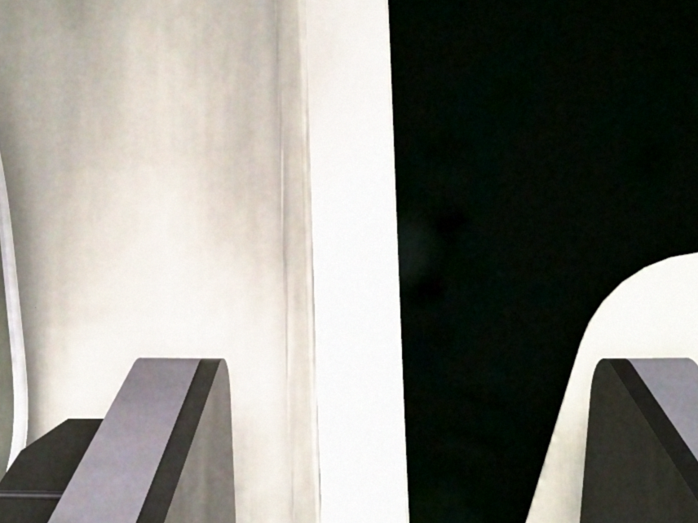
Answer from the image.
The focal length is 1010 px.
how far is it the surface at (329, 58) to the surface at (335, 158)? Around 0.008 metres.
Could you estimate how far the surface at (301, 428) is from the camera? Around 0.112 metres.
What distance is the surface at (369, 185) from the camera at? Around 0.077 metres.
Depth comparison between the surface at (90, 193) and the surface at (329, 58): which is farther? The surface at (90, 193).
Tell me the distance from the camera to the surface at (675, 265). Around 0.108 metres.
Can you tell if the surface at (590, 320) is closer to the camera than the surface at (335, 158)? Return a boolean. False
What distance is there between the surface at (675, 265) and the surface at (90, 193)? Around 0.068 metres.
